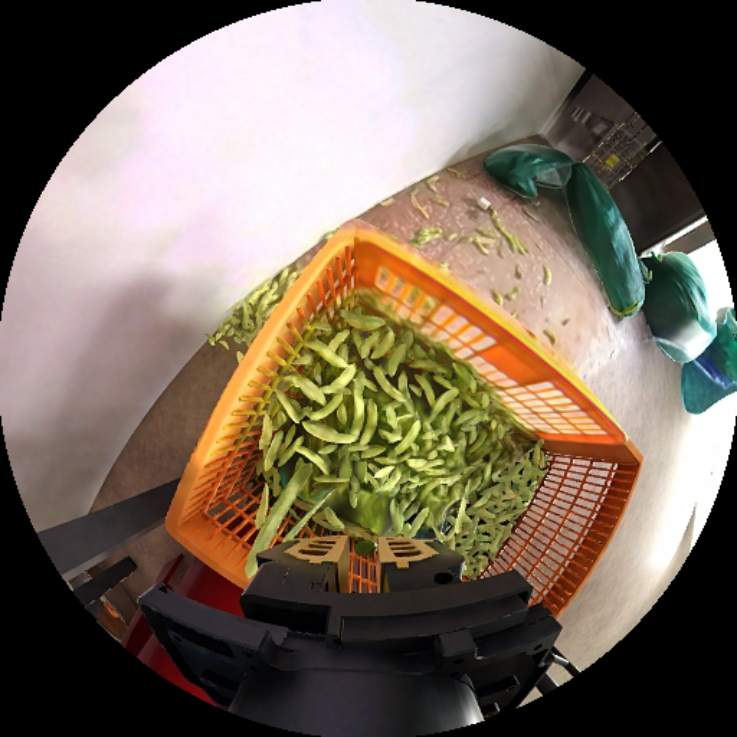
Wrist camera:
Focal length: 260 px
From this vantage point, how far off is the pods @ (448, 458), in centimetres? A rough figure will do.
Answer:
32 cm.
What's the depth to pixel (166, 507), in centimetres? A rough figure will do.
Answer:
23 cm.
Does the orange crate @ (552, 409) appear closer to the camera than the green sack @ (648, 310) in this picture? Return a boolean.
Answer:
True
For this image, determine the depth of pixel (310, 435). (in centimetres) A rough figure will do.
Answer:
31 cm.
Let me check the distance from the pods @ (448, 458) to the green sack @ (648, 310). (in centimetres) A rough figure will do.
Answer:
99 cm.
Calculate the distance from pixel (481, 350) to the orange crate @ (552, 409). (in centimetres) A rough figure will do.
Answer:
14 cm.
